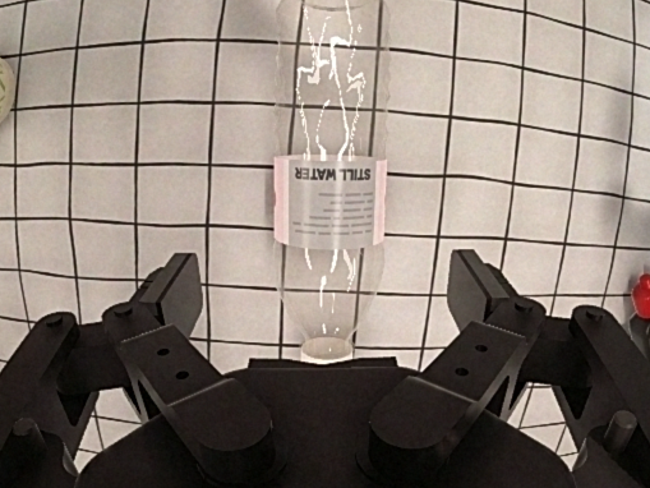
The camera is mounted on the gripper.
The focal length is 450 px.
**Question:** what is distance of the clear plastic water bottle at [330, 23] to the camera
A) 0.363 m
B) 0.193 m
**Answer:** B

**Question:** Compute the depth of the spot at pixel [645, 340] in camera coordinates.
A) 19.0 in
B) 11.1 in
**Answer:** B

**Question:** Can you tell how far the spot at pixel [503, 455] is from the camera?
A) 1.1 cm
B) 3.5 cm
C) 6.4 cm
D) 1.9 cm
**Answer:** C

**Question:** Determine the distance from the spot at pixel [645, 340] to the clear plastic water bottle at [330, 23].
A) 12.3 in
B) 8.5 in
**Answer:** A

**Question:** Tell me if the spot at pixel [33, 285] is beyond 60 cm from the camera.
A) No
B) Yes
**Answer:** A

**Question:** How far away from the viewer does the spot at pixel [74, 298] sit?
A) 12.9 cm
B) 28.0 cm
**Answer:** B

